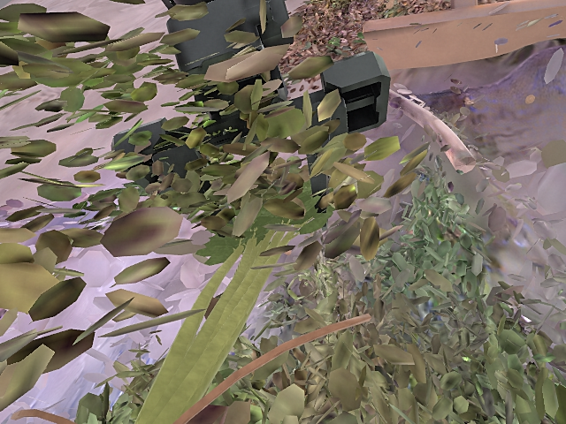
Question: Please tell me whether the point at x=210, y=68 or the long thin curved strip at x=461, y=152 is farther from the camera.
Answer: Looks like the long thin curved strip at x=461, y=152.

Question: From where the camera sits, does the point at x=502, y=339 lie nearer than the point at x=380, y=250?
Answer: Yes

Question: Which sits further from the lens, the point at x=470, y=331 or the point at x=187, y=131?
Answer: The point at x=470, y=331 is further away.

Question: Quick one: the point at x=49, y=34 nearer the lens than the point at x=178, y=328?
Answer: Yes

